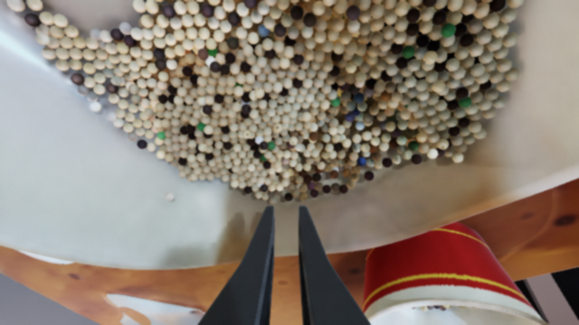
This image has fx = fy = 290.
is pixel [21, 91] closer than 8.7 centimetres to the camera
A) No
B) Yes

A)

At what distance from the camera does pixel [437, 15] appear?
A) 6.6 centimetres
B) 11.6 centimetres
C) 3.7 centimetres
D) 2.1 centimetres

B)

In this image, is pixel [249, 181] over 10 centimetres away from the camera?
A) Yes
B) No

A)

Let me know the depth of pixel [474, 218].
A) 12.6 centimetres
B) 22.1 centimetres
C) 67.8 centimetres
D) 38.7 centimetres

B)

